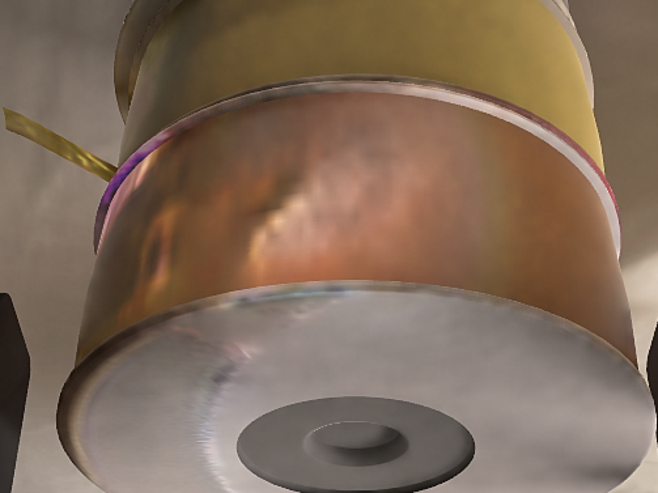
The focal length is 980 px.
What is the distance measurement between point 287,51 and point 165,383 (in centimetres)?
3.9

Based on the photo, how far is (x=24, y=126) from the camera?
0.14 meters

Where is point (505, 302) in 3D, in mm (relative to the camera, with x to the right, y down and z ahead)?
(16, 5, 90)

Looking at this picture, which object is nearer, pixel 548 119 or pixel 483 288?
pixel 483 288

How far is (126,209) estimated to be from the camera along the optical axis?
11.0 cm

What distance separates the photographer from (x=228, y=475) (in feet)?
0.40

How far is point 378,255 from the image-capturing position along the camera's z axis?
0.09 m

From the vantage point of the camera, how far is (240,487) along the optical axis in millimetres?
124

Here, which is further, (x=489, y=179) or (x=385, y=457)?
(x=385, y=457)

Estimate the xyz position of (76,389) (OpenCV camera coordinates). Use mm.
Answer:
(-27, 15, 104)

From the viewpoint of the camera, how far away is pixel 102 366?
0.10 m

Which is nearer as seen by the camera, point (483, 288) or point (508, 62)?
point (483, 288)

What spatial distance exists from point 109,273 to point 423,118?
1.48 inches

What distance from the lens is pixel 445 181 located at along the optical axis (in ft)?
0.32

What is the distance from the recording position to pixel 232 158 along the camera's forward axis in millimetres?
102

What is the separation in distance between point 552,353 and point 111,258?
1.89 inches

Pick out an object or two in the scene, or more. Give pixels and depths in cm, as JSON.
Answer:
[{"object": "ribbon spool", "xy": [143, 1], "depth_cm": 13.1}]
